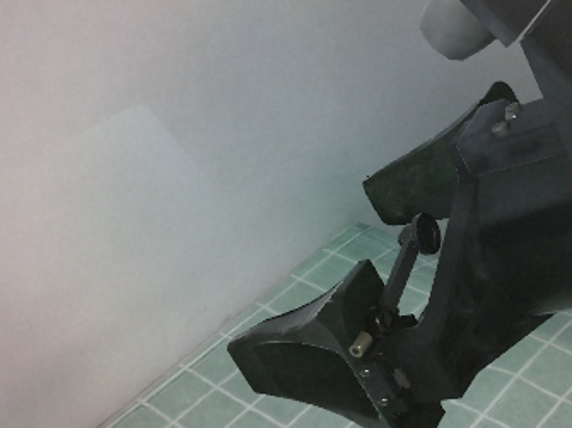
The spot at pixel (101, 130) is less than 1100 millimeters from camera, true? Yes.
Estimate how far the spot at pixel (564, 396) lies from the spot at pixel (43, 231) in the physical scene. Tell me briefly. Best guess: 403 millimeters.
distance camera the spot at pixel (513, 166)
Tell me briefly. The depth is 276 millimeters.
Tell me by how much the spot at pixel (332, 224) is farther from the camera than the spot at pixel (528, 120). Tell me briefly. About 652 millimeters further away.
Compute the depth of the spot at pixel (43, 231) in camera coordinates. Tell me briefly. It's about 673 millimeters away.
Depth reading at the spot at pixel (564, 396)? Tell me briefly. 708 millimeters, roughly.
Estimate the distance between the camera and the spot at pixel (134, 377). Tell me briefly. 780 millimeters, roughly.
